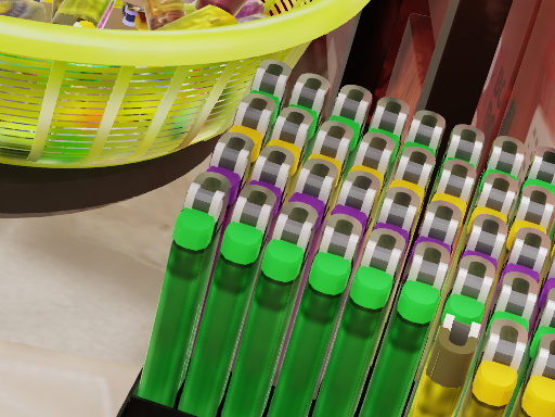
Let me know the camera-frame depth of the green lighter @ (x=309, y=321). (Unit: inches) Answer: 18.6 in
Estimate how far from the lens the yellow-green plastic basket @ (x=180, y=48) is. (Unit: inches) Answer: 31.8 in
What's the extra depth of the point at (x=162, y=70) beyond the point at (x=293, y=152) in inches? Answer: 12.8 in
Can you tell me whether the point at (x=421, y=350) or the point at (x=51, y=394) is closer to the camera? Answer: the point at (x=421, y=350)
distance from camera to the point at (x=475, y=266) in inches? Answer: 18.7 in
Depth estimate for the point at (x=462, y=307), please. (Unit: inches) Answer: 18.3 in
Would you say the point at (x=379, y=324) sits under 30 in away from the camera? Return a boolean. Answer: true
